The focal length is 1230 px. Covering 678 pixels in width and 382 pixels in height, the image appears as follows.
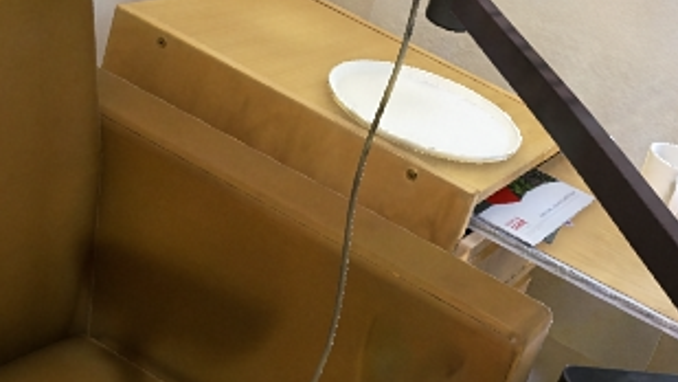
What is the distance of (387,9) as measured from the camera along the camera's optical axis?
1997mm

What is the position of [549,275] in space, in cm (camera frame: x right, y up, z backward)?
(33.9, -13.6, -196.5)

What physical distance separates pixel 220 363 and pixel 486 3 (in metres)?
0.832

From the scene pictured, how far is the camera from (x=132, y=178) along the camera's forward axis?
1.444 m

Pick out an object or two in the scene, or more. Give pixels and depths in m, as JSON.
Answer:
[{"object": "white plate", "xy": [415, 97], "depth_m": 1.655}, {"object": "brochure", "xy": [545, 203], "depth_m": 1.570}]

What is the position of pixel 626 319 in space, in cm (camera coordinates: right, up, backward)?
(45.3, -20.3, -191.7)

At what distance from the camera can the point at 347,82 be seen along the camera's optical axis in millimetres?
1627

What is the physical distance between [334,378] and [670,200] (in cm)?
49.7

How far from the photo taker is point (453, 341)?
1.283 m

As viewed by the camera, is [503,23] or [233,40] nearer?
[503,23]

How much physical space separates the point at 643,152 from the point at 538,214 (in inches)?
15.00

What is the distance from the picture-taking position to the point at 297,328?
1.379 meters

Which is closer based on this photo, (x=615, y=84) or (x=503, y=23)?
(x=503, y=23)

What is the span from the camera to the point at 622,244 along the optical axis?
5.049 ft

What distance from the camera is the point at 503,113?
5.489ft

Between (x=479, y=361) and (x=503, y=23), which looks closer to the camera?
(x=503, y=23)

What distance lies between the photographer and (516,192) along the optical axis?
1576mm

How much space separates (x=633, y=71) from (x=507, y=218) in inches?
17.77
